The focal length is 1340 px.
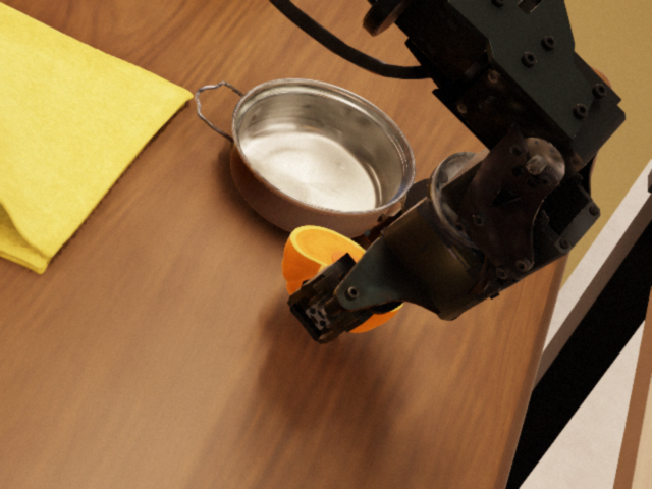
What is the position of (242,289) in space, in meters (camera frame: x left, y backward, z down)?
(0.039, -0.637, 0.022)

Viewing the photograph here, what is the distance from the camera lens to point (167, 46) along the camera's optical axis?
0.745 m

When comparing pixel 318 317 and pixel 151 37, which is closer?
pixel 318 317

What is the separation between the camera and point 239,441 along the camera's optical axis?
576 millimetres

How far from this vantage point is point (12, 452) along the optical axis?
537mm

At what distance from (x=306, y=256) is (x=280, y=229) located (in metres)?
0.080

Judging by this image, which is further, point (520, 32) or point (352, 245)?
point (352, 245)

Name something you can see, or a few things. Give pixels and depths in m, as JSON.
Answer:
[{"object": "silver metal pot", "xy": [345, 150], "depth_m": 0.730}]

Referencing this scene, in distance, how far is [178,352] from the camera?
59.9cm

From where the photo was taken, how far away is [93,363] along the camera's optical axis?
580 millimetres

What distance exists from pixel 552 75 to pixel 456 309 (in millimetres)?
123

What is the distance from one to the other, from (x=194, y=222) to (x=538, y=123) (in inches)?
9.65

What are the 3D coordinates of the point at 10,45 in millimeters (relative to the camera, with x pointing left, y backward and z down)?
(163, -693, -103)

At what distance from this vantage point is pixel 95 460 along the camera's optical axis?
1.793 feet

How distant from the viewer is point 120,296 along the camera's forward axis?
0.610 metres

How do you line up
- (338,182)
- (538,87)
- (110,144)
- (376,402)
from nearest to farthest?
(538,87) → (376,402) → (110,144) → (338,182)

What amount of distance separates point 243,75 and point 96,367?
0.231 m

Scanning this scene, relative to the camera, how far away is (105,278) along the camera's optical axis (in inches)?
24.21
